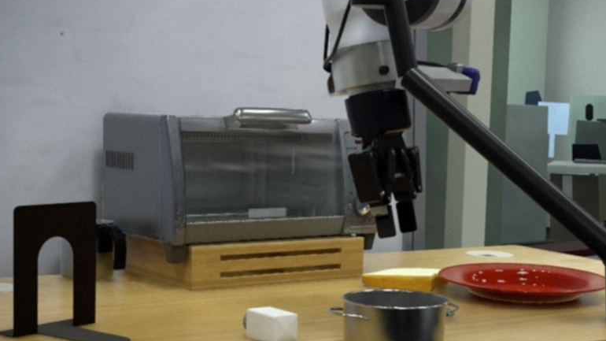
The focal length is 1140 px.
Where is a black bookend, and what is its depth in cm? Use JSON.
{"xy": [82, 224], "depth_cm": 132.2}
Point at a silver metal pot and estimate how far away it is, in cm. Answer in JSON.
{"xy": [389, 325], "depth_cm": 122.0}
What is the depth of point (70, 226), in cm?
130.8
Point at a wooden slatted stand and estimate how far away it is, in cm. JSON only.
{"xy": [267, 259], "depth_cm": 168.4}
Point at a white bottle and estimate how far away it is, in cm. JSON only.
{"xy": [257, 326], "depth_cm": 128.5}
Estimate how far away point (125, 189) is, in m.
1.686
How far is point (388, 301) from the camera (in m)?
1.332
